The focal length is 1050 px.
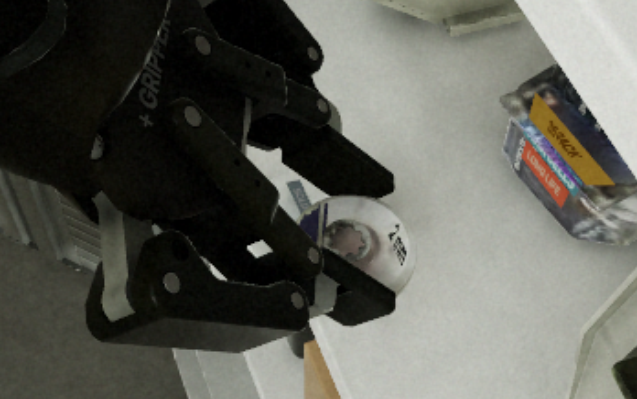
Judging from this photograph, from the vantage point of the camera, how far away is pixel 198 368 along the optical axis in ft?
4.903

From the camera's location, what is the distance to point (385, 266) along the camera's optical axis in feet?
1.150

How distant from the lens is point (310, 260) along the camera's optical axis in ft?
1.002

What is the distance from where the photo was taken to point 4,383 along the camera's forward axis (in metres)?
1.536

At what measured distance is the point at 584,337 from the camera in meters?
0.391

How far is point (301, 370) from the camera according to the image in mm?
835

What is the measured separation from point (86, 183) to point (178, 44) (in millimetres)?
51

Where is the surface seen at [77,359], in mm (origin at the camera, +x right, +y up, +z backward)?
(-356, -237, -1559)

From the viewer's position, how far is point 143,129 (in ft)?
0.894

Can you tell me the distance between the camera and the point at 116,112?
0.267 meters

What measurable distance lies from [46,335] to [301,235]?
1.350m

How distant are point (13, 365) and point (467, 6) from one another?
1149 millimetres

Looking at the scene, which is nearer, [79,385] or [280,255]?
[280,255]

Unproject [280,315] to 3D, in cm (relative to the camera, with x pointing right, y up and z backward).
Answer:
(-1.0, -3.2, -28.5)

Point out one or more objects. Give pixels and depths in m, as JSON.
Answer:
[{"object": "white disc", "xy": [330, 227], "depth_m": 0.356}]

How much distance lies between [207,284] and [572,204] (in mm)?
281

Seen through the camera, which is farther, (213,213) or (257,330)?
(213,213)
